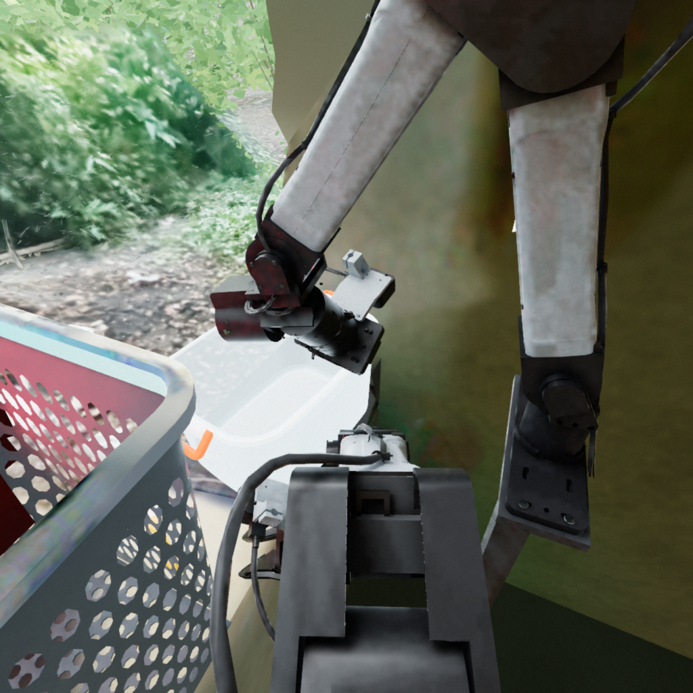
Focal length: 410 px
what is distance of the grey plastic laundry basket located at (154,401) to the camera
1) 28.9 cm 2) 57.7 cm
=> 1
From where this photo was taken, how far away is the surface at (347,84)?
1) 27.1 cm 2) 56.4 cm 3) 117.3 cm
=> 1
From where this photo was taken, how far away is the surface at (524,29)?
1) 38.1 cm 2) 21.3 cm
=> 2
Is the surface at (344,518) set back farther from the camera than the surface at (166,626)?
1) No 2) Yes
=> 1
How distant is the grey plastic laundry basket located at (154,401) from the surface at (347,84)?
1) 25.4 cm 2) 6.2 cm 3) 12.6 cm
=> 1
